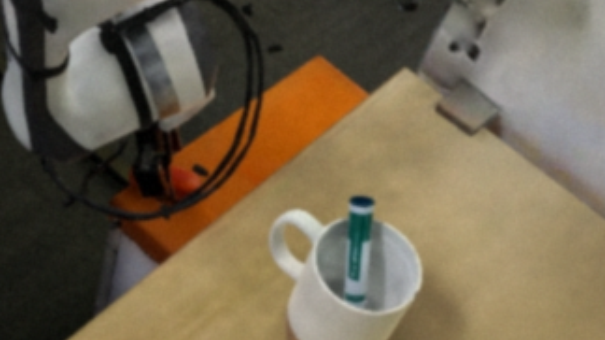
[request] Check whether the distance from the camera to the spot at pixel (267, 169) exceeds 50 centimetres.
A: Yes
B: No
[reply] A
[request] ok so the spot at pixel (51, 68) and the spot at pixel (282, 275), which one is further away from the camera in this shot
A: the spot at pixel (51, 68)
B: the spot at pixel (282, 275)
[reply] B
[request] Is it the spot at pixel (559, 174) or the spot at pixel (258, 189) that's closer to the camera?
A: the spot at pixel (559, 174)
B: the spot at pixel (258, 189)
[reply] B
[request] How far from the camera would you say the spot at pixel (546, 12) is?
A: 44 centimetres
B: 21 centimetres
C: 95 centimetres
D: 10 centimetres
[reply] C
